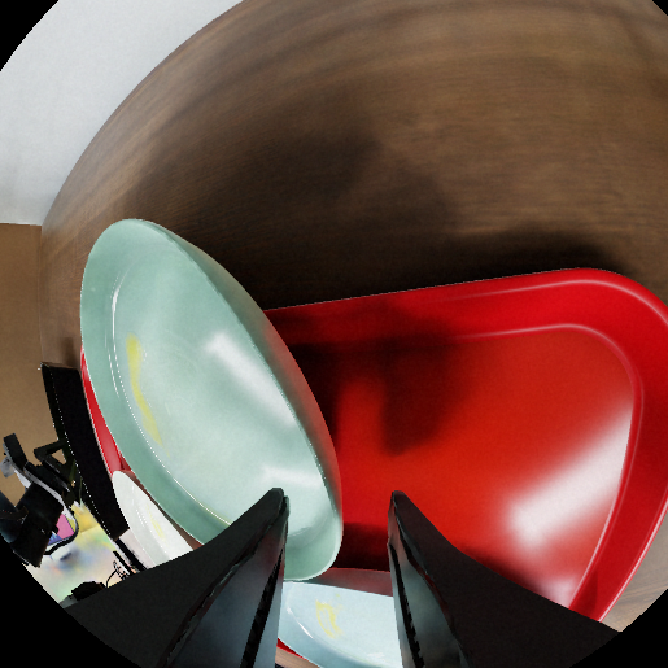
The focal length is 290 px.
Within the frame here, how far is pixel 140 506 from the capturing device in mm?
230

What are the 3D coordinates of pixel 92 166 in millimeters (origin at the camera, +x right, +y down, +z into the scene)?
(-310, -194, 233)

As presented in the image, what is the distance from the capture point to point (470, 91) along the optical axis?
0.221 feet

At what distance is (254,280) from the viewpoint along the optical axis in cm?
11.7

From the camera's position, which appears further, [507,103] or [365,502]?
[365,502]

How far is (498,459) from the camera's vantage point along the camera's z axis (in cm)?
7.9

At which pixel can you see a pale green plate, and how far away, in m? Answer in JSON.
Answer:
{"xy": [199, 391], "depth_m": 0.115}

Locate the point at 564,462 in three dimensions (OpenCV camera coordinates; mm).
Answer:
(74, 45, 69)

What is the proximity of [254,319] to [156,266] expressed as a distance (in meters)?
0.073

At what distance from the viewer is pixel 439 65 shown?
7.0 cm

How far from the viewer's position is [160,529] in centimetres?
21.6

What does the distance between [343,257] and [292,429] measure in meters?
0.062

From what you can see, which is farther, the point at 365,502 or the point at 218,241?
the point at 218,241

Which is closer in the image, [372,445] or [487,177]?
[487,177]

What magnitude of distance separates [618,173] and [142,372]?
230 millimetres

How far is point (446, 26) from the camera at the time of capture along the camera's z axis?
6.3 cm

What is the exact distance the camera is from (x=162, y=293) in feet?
0.363

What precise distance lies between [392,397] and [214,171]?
0.437 feet
